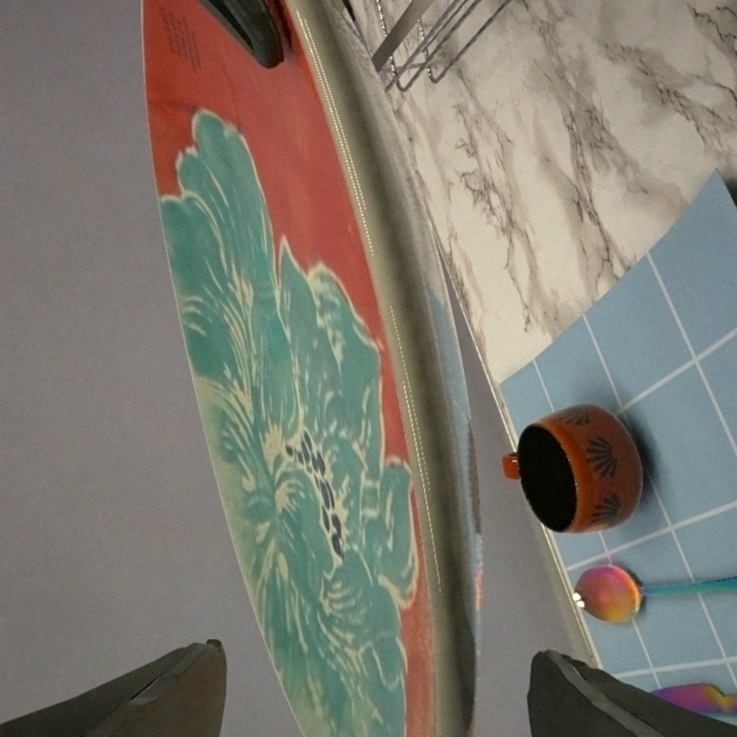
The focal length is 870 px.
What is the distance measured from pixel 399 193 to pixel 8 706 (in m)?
0.601

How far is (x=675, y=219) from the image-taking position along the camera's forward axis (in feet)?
1.621

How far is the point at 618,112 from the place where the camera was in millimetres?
523

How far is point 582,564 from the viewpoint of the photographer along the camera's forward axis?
25.52 inches

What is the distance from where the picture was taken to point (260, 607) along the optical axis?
10.68 inches

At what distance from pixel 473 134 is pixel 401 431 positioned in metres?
0.573

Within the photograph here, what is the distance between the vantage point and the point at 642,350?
0.542 meters

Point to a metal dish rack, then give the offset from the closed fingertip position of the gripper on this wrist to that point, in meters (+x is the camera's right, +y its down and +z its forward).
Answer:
(409, 17), offset (0.024, -0.248, 0.395)

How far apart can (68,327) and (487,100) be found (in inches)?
14.89

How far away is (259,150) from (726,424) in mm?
360

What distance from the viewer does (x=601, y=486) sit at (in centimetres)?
53.0

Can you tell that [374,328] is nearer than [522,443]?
Yes

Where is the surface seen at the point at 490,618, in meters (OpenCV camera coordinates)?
(0.098, 0.200, 0.692)

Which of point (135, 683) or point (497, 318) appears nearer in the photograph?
point (135, 683)

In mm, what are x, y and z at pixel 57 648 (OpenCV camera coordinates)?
(-220, 198, 611)

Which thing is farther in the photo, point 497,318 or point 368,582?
point 497,318

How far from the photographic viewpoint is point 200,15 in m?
0.215

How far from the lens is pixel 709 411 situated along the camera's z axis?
495mm
